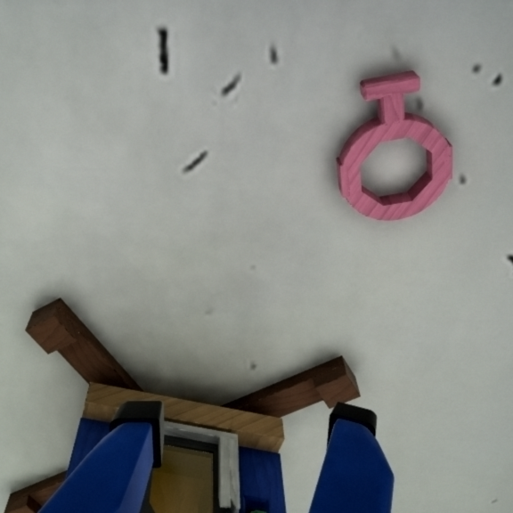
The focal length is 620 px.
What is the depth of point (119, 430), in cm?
15.3
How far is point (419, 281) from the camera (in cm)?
23.4
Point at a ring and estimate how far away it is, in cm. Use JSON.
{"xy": [365, 202], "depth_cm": 20.8}
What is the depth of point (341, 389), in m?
0.247
